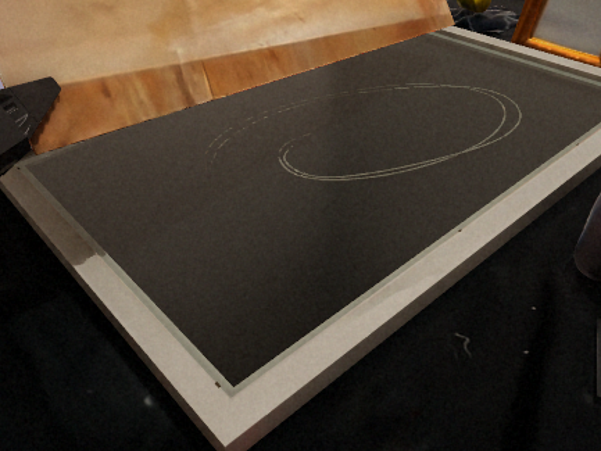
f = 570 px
Work out whether the spot at pixel (600, 437) or the spot at pixel (512, 10) is the more distant one.
Options: the spot at pixel (600, 437) | the spot at pixel (512, 10)
the spot at pixel (512, 10)
At what distance from the camera does the spot at pixel (533, 398) appear?
Options: 60 centimeters | 97 centimeters | 37 centimeters
37 centimeters
Estimate the camera's range to the spot at pixel (224, 36).
Options: 49 centimeters | 81 centimeters | 134 centimeters | 29 centimeters
49 centimeters
dist the spot at pixel (224, 36) to the spot at pixel (600, 437)?
Options: 28 centimeters | 40 centimeters | 58 centimeters | 19 centimeters
40 centimeters
